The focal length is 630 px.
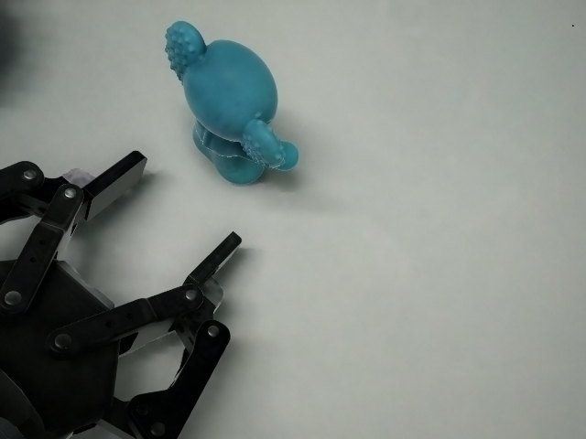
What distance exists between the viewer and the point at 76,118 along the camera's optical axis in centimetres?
33.5

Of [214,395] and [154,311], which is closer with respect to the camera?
[154,311]

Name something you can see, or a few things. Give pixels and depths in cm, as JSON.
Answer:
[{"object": "light blue toy", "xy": [223, 111], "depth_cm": 26.3}]

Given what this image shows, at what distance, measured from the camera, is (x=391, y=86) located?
361mm

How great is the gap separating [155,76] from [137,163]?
2.59 inches

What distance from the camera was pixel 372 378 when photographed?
0.324 meters

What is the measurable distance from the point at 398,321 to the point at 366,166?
86mm

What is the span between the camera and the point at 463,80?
1.204ft

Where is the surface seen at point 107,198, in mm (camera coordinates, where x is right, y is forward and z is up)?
(-89, 303, 10)

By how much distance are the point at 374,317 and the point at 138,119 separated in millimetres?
165

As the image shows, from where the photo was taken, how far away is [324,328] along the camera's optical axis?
12.84 inches

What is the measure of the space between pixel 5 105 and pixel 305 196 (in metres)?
0.166

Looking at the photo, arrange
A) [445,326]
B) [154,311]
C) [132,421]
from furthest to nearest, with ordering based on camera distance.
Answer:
[445,326]
[154,311]
[132,421]

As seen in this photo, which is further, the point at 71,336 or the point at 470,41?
the point at 470,41

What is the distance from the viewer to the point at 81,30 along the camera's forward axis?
0.346 meters

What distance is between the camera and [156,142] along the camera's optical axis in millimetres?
337

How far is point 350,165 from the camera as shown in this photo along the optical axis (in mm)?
347

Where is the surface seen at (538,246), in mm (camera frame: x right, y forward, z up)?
(136, 350, -15)
